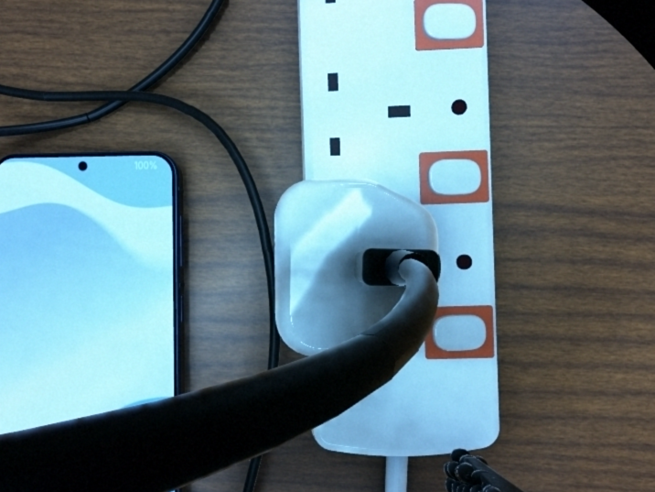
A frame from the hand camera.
(1) how far is the surface at (372, 300) off the gripper centerline, left or right? (in m)
Solution: Right by 0.017 m.
(2) Robot self-check: advance 0.2 m in gripper direction; still short of the surface at (624, 315)? Yes or no?
Solution: No.
(3) Is the gripper pointing at the surface at (101, 275) tightly enough, meaning within 0.034 m? Yes or no?
Solution: No.
(4) In order to align with the surface at (624, 315), should the arm translate left or right?
Solution: Right.
